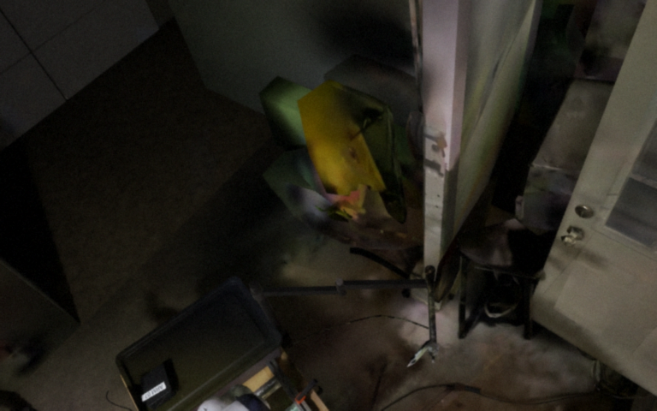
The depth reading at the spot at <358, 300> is 3.11 metres.
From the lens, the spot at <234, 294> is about 2.19 metres away.
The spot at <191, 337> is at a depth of 2.10 metres.
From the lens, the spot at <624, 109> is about 1.51 metres away.
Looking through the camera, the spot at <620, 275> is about 2.01 metres away.
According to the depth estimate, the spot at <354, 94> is 2.53 metres from the camera.
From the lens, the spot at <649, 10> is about 1.28 metres away.
